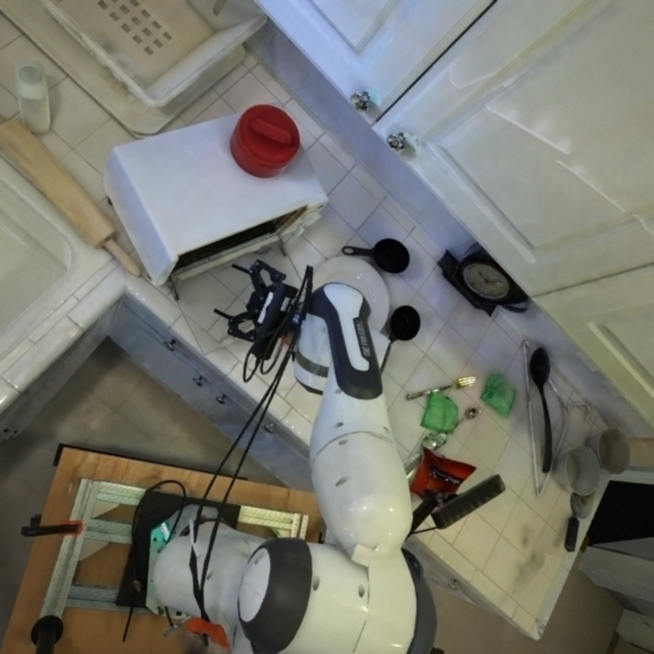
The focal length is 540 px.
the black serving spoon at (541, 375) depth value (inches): 59.4
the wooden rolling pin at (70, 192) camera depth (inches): 40.7
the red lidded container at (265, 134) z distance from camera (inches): 38.6
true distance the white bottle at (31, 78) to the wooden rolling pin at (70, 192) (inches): 7.8
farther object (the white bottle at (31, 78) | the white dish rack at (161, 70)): white dish rack
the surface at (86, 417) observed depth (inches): 73.4
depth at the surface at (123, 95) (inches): 45.7
